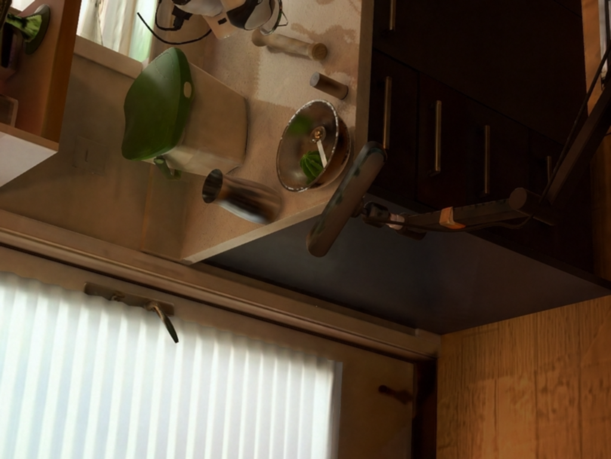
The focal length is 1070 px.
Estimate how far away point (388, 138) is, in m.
2.223
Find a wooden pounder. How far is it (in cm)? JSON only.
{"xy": [298, 46], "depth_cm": 238.3}
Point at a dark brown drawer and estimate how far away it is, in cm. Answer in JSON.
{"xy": [448, 109], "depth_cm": 242.8}
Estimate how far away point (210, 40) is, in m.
2.796
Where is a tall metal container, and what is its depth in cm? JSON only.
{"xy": [249, 202], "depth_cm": 226.9}
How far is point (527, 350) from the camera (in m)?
2.863
